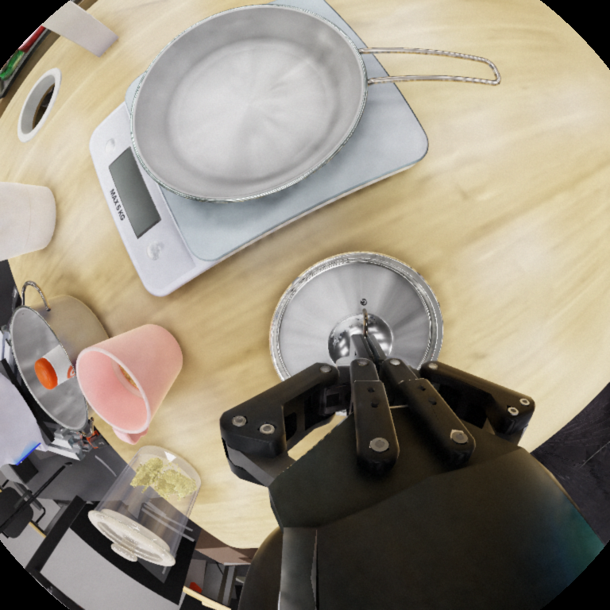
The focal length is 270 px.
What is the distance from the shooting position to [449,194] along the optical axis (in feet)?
0.488

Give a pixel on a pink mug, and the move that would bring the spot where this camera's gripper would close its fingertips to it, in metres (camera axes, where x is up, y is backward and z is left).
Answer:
(117, 400), offset (-0.042, 0.014, 0.174)

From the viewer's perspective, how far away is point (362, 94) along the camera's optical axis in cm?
9.1

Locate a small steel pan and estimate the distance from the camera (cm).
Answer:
(261,90), 11.2 cm

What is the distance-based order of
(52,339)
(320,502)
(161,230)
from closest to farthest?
(320,502)
(161,230)
(52,339)

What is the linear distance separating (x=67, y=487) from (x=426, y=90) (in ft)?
3.512

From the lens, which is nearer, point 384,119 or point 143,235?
point 384,119

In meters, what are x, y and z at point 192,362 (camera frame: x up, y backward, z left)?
(-0.045, -0.190, 0.087)

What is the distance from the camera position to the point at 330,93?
111 mm

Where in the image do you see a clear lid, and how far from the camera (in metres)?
[148, 549], 0.142 metres

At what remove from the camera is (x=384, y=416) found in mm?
76

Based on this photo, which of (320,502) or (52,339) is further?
(52,339)

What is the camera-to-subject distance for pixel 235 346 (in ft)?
0.606

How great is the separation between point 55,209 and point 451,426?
317mm

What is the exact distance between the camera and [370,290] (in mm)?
163

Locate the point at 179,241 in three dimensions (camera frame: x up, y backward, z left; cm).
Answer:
(3.9, -14.9, 7.8)

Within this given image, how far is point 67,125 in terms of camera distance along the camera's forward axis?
0.446ft

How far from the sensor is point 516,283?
0.162m

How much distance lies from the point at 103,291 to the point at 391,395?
8.91 inches
